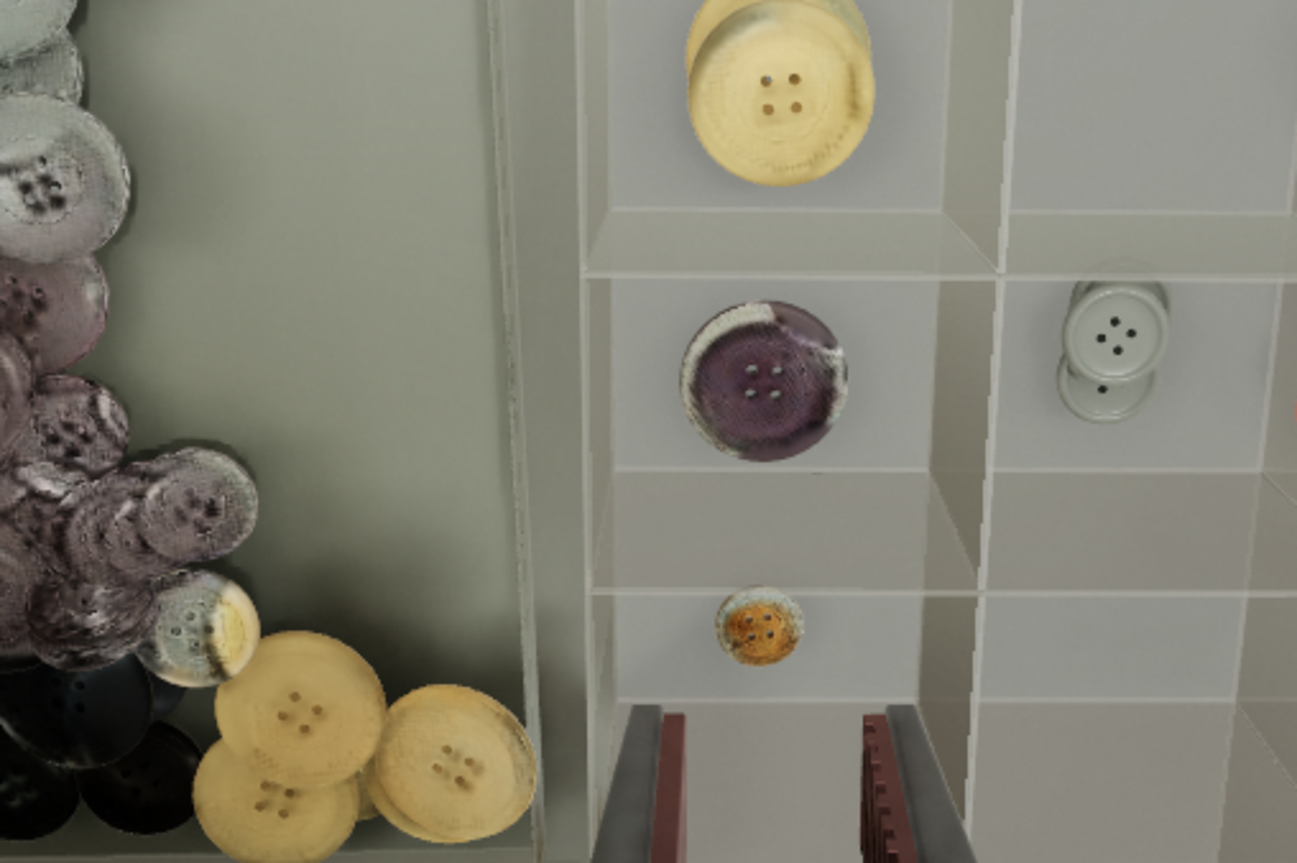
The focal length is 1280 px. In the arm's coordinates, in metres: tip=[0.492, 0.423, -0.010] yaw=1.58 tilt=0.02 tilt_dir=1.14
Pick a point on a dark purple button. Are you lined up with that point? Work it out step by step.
Dark purple button: at (705, 379)
Going straight down, the gripper lands at: (756, 563)
Error right in the image ~ -0.009 m
Error up in the image ~ 0.036 m
Image right, in the arm's axes = (cos(yaw), sin(yaw)) = (cos(1.58), sin(1.58)) = (-0.009, 1.000)
Image up, in the arm's axes = (-sin(yaw), cos(yaw)) = (-1.000, -0.009)
Move = error right * image right + error up * image up = -0.009 * (-0.009, 1.000) + 0.036 * (-1.000, -0.009) = (-0.036, -0.009) m
New position = tip + move = (0.492, 0.423) + (-0.036, -0.009) = (0.456, 0.414) m
Length of the move = sqrt((-0.036)**2 + (-0.009)**2) = 0.037 m
Lined up (within 0.02 m)? 0.037 >= 0.02, so no
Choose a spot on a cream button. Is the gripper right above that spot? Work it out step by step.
Cream button: at (746, 49)
Going straight down, the gripper lands at: (756, 563)
Error right in the image ~ -0.002 m
Error up in the image ~ 0.092 m
Image right, in the arm's axes = (cos(yaw), sin(yaw)) = (cos(1.58), sin(1.58)) = (-0.009, 1.000)
Image up, in the arm's axes = (-sin(yaw), cos(yaw)) = (-1.000, -0.009)
Move = error right * image right + error up * image up = -0.002 * (-0.009, 1.000) + 0.092 * (-1.000, -0.009) = (-0.092, -0.003) m
New position = tip + move = (0.492, 0.423) + (-0.092, -0.003) = (0.400, 0.420) m
Length of the move = sqrt((-0.092)**2 + (-0.003)**2) = 0.092 m
Lined up (within 0.02 m)? 0.092 >= 0.02, so no
